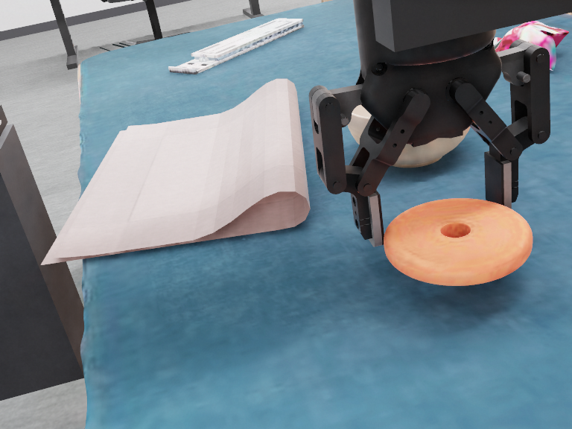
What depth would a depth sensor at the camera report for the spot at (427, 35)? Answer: 0.272m.
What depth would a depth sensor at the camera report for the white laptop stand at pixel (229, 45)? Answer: 1.012m.
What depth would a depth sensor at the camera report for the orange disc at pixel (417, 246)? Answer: 0.372m.
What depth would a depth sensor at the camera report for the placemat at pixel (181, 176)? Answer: 0.604m.
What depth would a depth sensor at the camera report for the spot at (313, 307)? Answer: 0.398m.
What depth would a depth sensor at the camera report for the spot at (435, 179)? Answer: 0.525m.
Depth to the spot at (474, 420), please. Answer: 0.302m.
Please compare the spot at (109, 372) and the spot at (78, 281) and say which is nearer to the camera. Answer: The spot at (109, 372).
